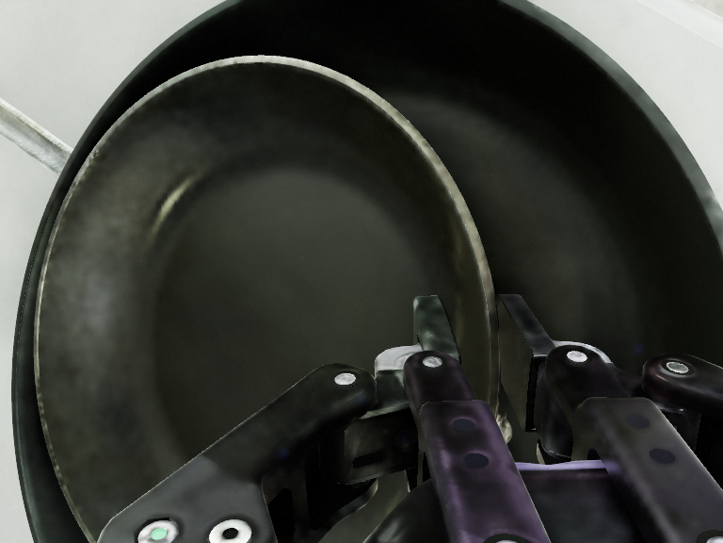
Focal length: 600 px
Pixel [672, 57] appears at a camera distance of 19.5 centimeters.
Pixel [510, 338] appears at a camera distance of 15.3 centimeters.
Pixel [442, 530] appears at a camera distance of 8.2 centimeters.
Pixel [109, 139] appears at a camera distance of 24.6 centimeters.
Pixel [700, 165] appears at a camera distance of 18.8 centimeters.
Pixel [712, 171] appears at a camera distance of 18.7 centimeters.
